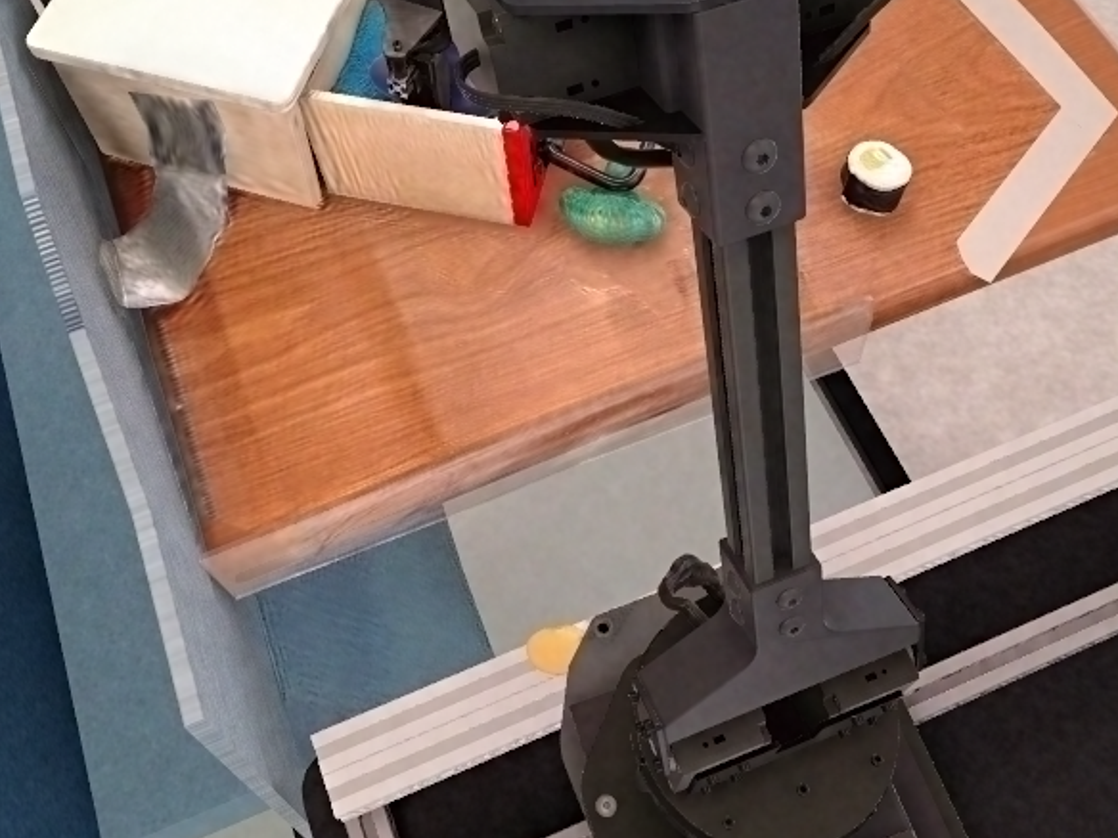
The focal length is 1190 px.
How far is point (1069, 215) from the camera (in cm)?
65.1
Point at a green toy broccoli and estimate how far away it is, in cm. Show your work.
Pixel: (596, 207)
Edges: (563, 213), (665, 218)
Size in the image = √((665 - 563)² + (218 - 213)²) = 102 px
Real size ≈ 5.6 cm
Distance from the camera = focal length × real size / size in the image = 1190 × 5.6 / 102 = 65.3 cm
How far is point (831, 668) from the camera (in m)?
0.40
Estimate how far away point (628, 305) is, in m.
0.64
